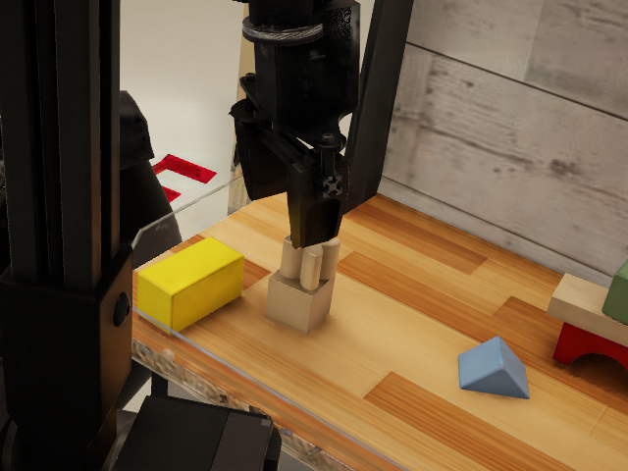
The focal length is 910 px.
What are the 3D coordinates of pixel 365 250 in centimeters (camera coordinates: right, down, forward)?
(3.5, 1.0, 61.9)

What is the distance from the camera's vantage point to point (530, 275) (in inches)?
24.29

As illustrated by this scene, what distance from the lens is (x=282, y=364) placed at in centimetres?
51.1

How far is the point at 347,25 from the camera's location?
440 millimetres

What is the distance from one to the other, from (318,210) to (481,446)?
15.0 cm

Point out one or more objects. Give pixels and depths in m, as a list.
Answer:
- natural wood cube (301, 319): 0.529 m
- red arch block (569, 339): 0.527 m
- blue triangular block (492, 374): 0.502 m
- yellow block (194, 279): 0.516 m
- natural wood plank (581, 302): 0.515 m

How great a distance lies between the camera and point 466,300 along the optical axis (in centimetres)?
58.3

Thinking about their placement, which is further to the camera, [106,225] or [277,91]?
[277,91]

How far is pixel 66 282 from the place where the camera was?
0.21m

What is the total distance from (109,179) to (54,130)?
0.02 m

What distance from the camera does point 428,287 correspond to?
23.24 inches

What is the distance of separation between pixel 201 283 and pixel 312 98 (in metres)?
0.13

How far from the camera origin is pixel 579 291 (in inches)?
20.64

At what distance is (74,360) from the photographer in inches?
8.66

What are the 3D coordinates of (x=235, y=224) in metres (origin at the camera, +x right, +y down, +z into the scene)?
(-0.054, -0.008, 0.628)

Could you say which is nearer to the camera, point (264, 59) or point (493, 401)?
point (264, 59)

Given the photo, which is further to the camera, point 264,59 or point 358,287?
point 358,287

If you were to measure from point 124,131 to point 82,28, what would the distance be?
1.726 feet
